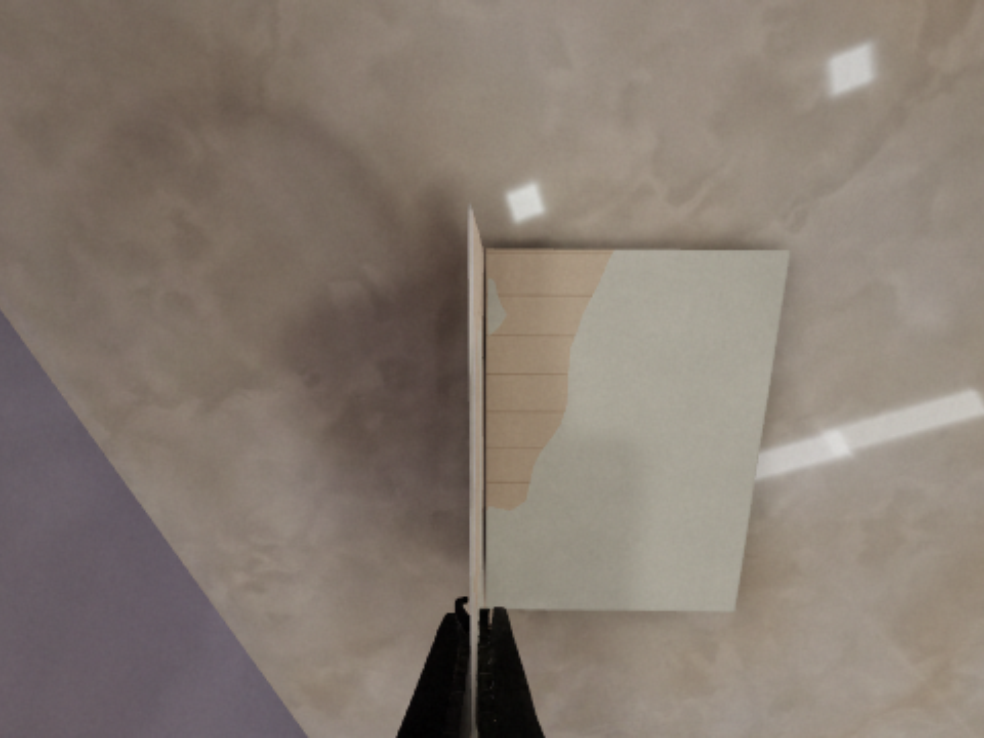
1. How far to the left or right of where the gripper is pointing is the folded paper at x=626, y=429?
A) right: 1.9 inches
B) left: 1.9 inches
A) right: 1.9 inches
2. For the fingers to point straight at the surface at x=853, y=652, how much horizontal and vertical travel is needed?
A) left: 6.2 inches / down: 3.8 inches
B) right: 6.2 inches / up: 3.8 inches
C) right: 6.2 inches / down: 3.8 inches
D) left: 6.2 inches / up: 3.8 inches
C) right: 6.2 inches / down: 3.8 inches
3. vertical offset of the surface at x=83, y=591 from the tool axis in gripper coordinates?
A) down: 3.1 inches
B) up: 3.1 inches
A) down: 3.1 inches
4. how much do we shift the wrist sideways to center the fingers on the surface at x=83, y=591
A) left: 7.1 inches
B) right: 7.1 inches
A) left: 7.1 inches
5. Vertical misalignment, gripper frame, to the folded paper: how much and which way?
Up: 0.5 inches
